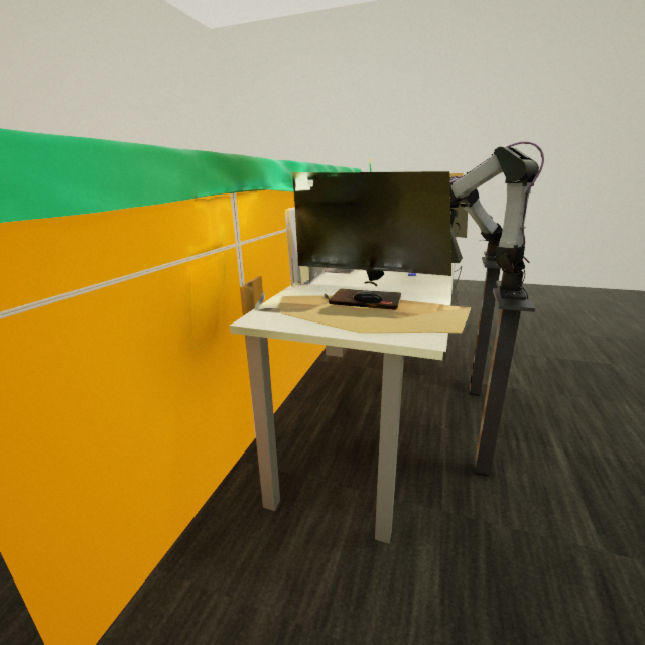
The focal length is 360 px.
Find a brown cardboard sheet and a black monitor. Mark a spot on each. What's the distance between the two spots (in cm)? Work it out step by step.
Brown cardboard sheet: pixel (317, 309), depth ≈ 117.0 cm
Black monitor: pixel (379, 218), depth ≈ 112.9 cm
Difference across the image ≈ 34.2 cm
Depth difference = 117.0 - 112.9 = 4.1 cm
Distance = sqrt(difference across the image^2 + depth difference^2) = sqrt(34.2^2 + 4.1^2) = 34.4 cm
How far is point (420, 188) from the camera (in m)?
1.069
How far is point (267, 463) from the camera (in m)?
1.260
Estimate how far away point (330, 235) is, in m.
1.194
